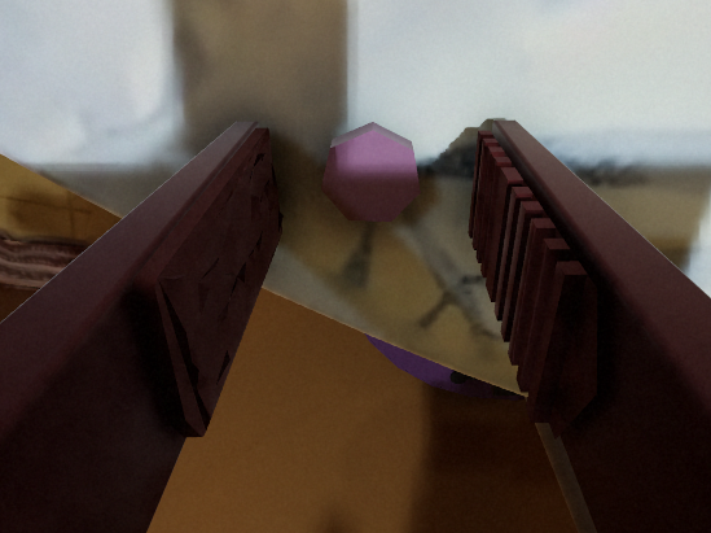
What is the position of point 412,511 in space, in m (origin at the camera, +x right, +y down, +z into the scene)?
(0.081, 0.306, 0.615)

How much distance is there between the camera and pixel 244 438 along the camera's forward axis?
64.4 cm

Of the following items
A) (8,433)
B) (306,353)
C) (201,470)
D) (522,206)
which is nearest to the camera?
(8,433)

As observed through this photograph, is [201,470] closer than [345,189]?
No

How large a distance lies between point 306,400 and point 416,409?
178mm

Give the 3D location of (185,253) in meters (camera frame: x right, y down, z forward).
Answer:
(-0.016, -0.002, 0.044)

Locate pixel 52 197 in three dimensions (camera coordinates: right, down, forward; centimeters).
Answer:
(-60.0, -15.0, 92.4)

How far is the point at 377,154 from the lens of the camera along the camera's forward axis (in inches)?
2.91

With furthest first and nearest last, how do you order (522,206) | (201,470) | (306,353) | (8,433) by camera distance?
(306,353)
(201,470)
(522,206)
(8,433)

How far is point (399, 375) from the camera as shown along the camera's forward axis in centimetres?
79.2

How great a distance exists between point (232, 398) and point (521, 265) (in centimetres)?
68.8

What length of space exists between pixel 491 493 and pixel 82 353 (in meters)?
0.73

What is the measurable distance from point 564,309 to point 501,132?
3.7cm

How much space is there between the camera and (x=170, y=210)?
0.159 feet

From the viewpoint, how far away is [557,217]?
46 millimetres

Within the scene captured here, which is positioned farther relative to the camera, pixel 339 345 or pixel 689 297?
pixel 339 345

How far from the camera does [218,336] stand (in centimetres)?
5.4

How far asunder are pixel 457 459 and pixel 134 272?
0.73 metres

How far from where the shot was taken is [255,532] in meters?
0.56

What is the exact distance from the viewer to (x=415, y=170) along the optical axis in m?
0.07

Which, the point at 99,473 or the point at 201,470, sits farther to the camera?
the point at 201,470

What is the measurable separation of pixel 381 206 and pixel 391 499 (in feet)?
2.05

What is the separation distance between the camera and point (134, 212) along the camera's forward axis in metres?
0.05
